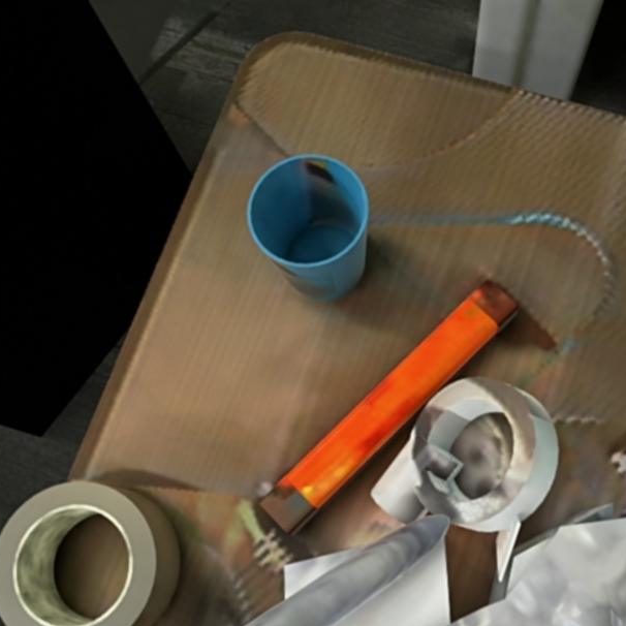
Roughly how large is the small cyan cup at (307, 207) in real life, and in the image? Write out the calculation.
Real span ≈ 10.1 cm
Edges: (307, 154), (307, 298)
Span in the image = 298 - 154 = 144 px
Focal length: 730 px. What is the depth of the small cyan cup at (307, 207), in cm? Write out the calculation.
Distance from the camera = focal length · real span / span in the image = 730 · 10.1 / 144 = 51.2 cm
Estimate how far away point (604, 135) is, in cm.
55.3
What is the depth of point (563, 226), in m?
0.54
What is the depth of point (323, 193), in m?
0.51
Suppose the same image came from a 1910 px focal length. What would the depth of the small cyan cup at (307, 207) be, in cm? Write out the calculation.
Distance from the camera = focal length · real span / span in the image = 1910 · 10.1 / 144 = 134.0 cm
